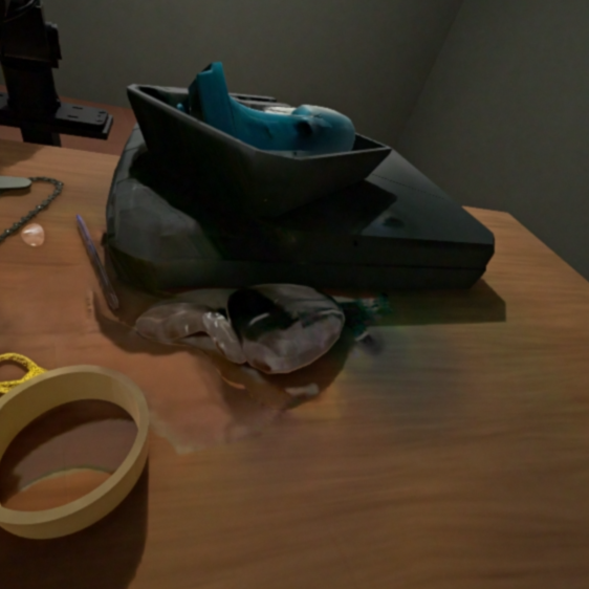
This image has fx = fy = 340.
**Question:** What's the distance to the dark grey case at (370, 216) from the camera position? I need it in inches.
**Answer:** Approximately 16.2 inches

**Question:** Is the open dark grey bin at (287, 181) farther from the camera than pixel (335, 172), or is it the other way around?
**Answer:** Pixel (335, 172)

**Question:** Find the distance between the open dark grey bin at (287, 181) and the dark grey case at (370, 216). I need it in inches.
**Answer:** Approximately 5.5 inches

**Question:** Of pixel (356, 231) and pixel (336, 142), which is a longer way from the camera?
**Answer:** Pixel (336, 142)

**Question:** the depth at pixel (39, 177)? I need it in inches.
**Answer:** Approximately 15.9 inches

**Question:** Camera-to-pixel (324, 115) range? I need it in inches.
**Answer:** Approximately 16.9 inches

